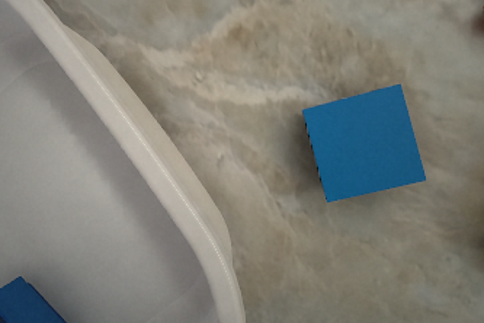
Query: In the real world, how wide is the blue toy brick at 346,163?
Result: About 0.032 m.
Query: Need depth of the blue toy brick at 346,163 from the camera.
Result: About 0.131 m.
